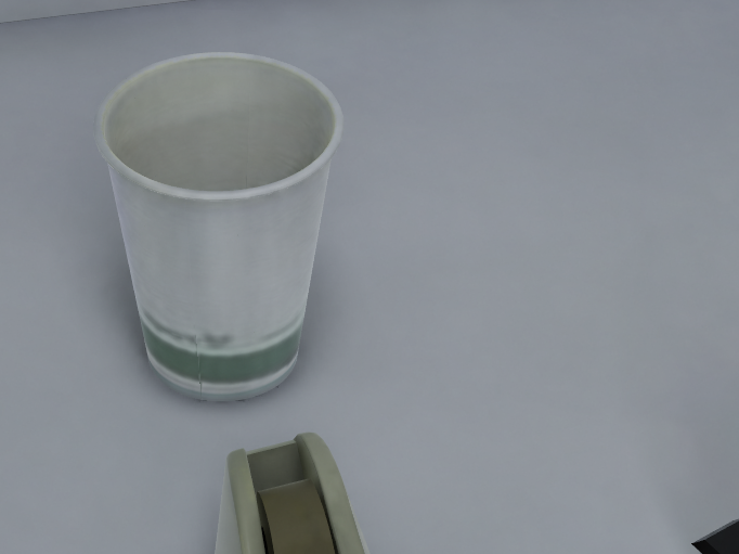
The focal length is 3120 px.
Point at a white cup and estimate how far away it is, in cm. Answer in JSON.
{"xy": [236, 247], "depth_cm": 110.4}
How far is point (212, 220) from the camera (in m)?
1.09
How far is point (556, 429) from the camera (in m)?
1.15
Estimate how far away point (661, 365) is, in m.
1.18
